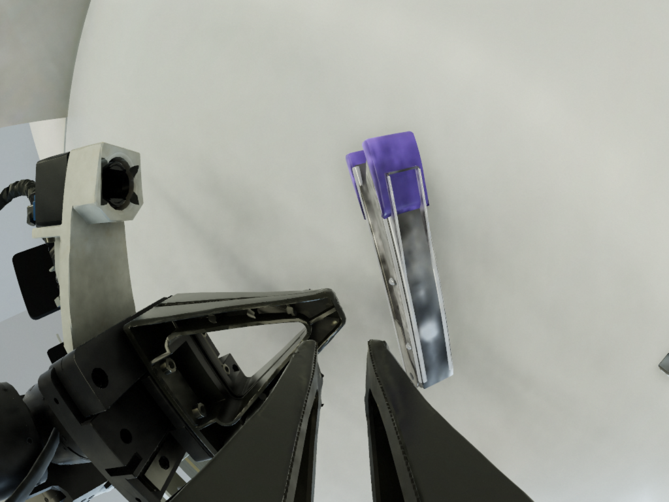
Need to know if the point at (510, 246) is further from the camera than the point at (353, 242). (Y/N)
N
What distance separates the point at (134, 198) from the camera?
The camera sees the point at (134, 198) at a depth of 11.9 cm.
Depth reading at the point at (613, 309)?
The z-distance from the camera to the point at (613, 309) is 10.2 cm.
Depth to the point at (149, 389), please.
As far as I can tell, the point at (149, 389) is 9.1 cm from the camera.
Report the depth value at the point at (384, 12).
The camera depth at the point at (384, 12) is 11.5 cm.
